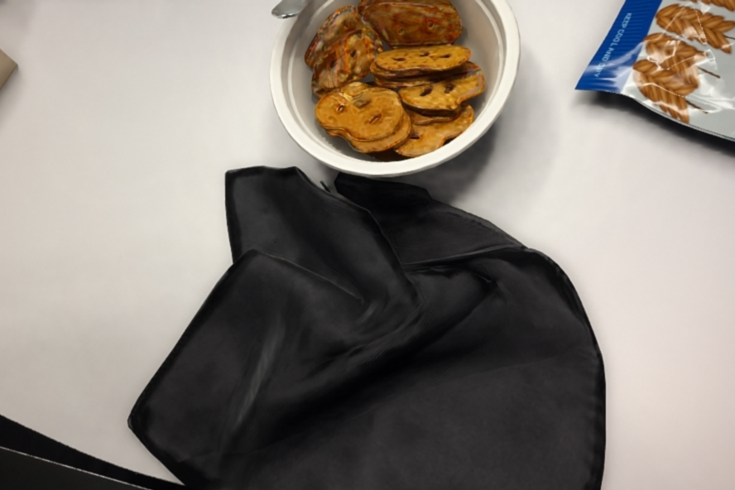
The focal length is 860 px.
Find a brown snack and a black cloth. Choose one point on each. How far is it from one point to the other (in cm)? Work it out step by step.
Brown snack: at (399, 16), depth ≈ 55.4 cm
Black cloth: at (332, 333), depth ≈ 53.7 cm
Gap in the image plane ≈ 20.8 cm
Depth gap = 55.4 − 53.7 = 1.7 cm
Total distance = √(gap in the image plane² + depth gap²) = √(20.8² + 1.7²) = 20.9 cm
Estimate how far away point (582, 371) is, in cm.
49.7
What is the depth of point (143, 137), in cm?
62.6
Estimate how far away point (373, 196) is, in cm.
56.1
